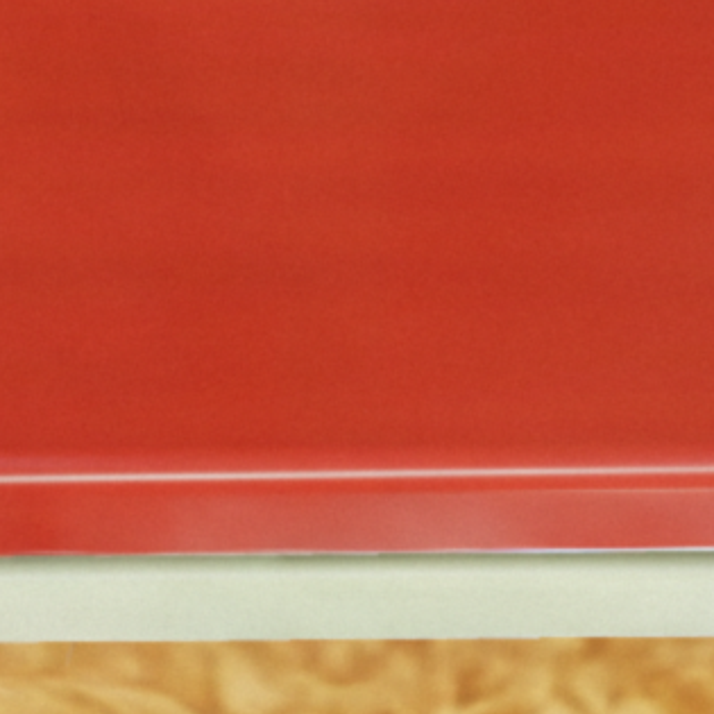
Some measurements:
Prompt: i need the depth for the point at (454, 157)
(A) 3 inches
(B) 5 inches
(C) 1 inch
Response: A

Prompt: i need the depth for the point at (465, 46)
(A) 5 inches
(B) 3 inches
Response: B

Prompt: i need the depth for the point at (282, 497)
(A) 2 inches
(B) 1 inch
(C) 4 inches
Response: A

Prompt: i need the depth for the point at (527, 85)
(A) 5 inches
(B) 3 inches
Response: B

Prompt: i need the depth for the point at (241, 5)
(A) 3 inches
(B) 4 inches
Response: A

